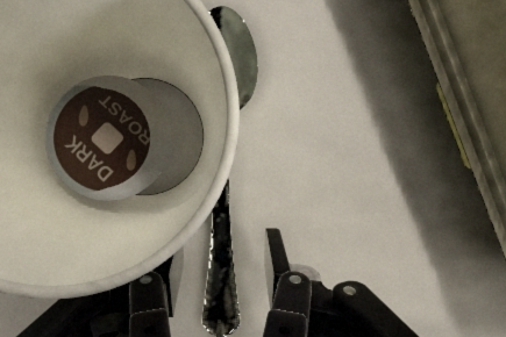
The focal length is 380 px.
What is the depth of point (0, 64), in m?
0.125
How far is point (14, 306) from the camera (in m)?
0.206
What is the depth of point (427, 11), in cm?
16.9
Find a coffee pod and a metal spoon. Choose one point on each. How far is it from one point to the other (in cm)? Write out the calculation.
Coffee pod: pixel (121, 119), depth ≈ 15.3 cm
Metal spoon: pixel (216, 299), depth ≈ 20.3 cm
Offset across the image ≈ 9.7 cm
Depth offset = 20.3 - 15.3 = 5.0 cm
Total distance = sqrt(offset across the image^2 + depth offset^2) = sqrt(9.7^2 + 5.0^2) = 10.9 cm
